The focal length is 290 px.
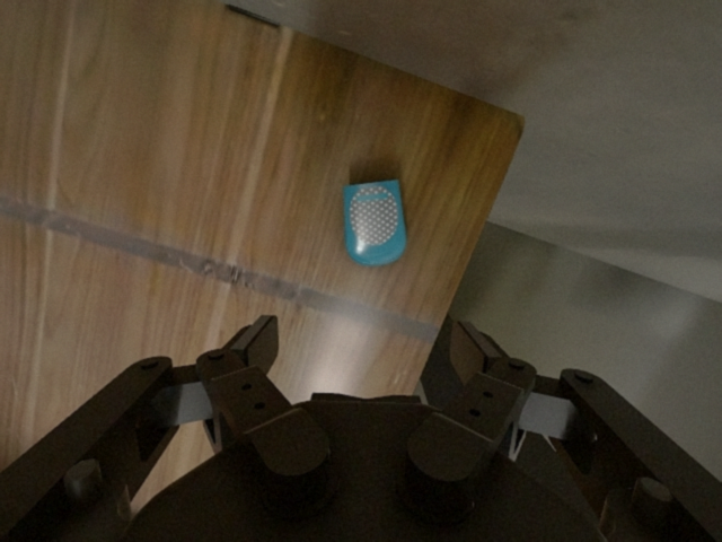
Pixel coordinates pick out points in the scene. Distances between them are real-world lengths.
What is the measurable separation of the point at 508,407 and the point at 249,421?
6.0 centimetres

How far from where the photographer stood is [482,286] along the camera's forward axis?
1188mm

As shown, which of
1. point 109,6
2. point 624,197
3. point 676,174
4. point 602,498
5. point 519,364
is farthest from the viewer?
point 624,197

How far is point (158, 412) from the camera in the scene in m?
0.091

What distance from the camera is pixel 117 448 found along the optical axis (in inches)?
2.73

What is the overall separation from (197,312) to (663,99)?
0.399 metres

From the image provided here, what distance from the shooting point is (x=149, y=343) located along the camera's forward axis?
305mm

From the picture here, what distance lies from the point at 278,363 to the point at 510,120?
0.321 m

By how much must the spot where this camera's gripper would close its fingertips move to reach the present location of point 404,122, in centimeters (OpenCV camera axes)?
(3.6, -16.1, 10.7)

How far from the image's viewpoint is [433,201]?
0.889 feet

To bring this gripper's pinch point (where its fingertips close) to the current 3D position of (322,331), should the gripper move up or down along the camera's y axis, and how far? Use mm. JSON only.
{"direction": "down", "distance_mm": 31}

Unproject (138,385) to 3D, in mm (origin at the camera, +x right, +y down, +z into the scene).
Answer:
(-63, 32, 82)

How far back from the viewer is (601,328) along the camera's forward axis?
1224mm

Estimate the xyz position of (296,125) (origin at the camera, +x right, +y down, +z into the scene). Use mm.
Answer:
(-57, -128, 258)

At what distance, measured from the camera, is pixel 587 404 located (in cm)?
8.0

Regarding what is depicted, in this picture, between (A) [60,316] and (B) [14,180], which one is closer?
(B) [14,180]

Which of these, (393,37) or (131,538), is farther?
(393,37)

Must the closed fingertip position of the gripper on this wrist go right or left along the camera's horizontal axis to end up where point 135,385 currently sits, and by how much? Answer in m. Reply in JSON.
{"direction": "left", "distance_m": 0.065}

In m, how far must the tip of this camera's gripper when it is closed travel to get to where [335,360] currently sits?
0.173

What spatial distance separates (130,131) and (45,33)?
0.095 meters

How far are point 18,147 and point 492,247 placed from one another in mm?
1216

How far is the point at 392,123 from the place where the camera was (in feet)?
0.842

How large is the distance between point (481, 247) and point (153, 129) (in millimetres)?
1111

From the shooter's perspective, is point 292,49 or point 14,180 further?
point 14,180

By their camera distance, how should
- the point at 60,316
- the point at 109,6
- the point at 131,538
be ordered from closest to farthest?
the point at 131,538
the point at 109,6
the point at 60,316

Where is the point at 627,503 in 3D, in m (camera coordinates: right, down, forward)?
(0.055, 0.048, 0.060)

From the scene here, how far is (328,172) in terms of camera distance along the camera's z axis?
26.6cm
